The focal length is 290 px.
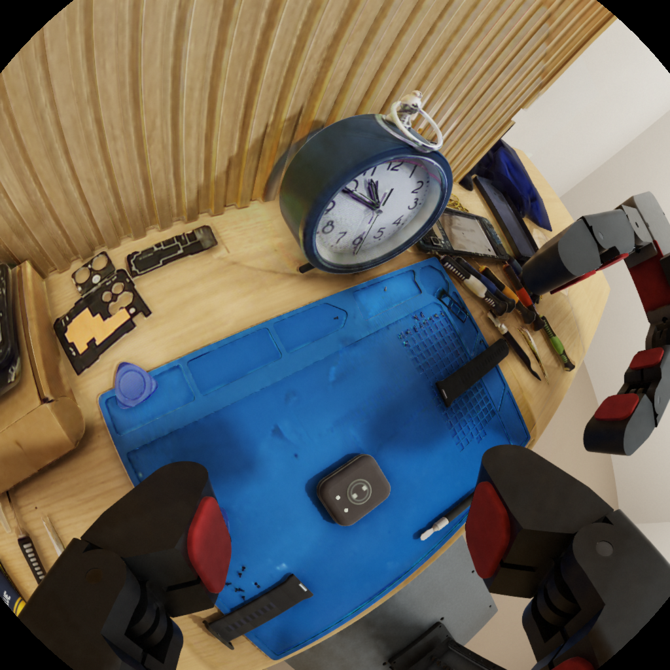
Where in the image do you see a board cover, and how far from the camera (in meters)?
[79, 327], 0.148 meters

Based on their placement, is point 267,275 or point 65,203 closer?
point 65,203

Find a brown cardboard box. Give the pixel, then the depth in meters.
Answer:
(34, 432), 0.098 meters

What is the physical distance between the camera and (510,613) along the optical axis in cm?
89.0

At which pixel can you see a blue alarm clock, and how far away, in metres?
[354, 199], 0.171 metres

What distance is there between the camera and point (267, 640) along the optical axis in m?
0.12

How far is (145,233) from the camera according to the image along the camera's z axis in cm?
18.7

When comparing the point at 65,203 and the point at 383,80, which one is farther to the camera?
the point at 383,80

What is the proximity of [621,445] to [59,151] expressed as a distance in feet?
1.24

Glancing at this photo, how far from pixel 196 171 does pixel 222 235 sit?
0.193 ft

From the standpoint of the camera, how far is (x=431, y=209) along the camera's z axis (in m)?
0.20

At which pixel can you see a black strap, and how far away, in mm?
(452, 387), 234 mm

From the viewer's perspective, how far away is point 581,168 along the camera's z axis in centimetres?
105.9

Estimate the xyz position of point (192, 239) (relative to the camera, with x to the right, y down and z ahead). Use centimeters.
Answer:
(-10.9, -7.3, 19.7)

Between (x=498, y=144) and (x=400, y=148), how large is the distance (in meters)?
0.46

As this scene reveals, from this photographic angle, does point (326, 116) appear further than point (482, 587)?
No

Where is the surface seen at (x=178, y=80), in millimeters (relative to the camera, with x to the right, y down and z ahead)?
(-84, -137, 99)

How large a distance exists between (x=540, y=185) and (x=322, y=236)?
0.76 meters

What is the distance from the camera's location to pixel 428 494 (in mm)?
199

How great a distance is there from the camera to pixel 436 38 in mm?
121

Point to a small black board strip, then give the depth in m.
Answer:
(169,252), 0.188 m

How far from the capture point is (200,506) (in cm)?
7.9
